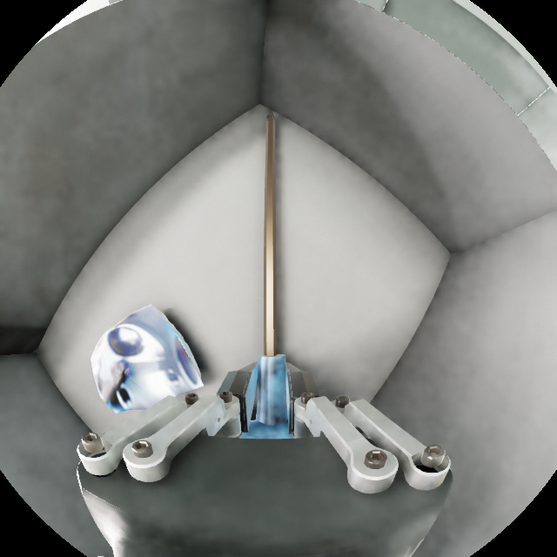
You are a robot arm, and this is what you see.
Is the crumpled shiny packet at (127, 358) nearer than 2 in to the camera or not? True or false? false
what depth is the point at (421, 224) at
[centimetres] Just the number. 20.1
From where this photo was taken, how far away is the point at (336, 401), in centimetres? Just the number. 7.5
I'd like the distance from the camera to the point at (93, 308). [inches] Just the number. 6.1
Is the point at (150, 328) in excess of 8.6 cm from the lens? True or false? true
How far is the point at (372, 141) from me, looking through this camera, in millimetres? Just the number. 168
